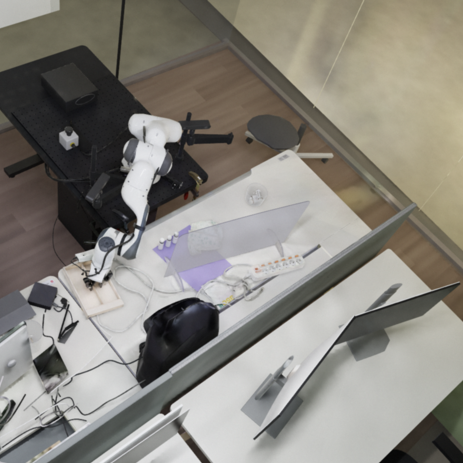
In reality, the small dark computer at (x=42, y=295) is 0.11 m wide.
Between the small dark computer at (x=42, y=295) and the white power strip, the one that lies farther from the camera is the white power strip.
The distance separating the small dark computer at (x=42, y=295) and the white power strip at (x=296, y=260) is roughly 1.29 m.
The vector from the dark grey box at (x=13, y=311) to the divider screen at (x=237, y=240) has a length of 1.09 m.
